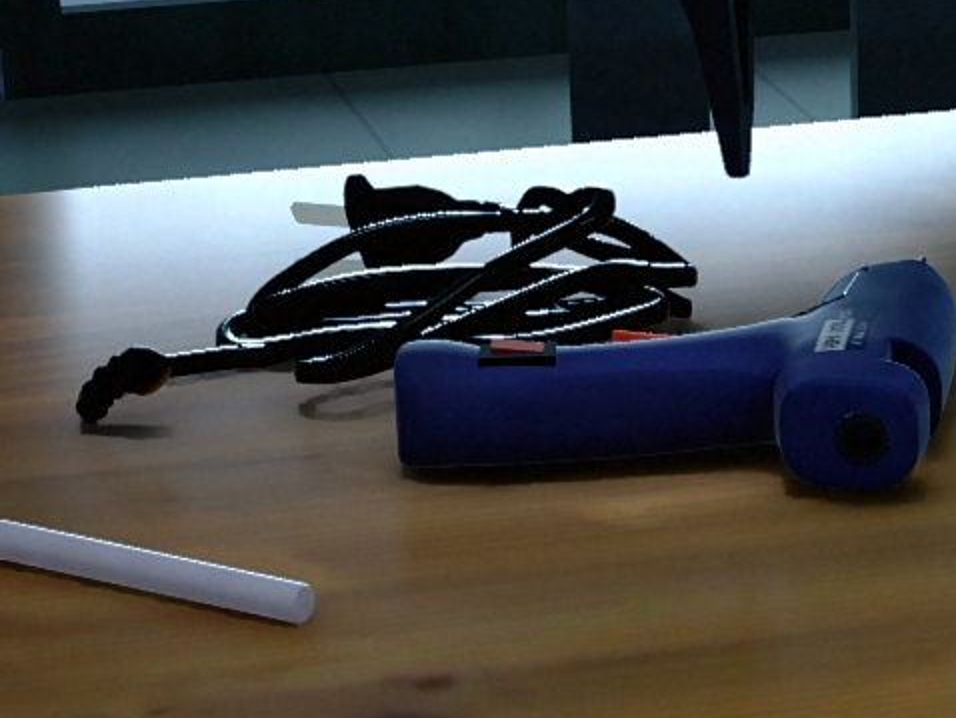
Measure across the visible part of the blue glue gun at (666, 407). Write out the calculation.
Physical size: about 11.0 cm
Edge pixels: (398, 447), (953, 365)
Apparent size = sqrt((953 - 398)^2 + (447 - 365)^2) = 561 px
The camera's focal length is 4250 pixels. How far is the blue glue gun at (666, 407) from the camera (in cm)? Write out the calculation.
Distance from the camera = focal length * physical size / apparent size = 4250 * 11.0 / 561 = 83.3 cm
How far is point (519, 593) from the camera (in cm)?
77.2
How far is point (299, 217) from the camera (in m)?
0.95
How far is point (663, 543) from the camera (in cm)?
79.6
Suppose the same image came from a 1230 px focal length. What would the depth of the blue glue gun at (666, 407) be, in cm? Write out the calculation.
Distance from the camera = focal length * physical size / apparent size = 1230 * 11.0 / 561 = 24.1 cm
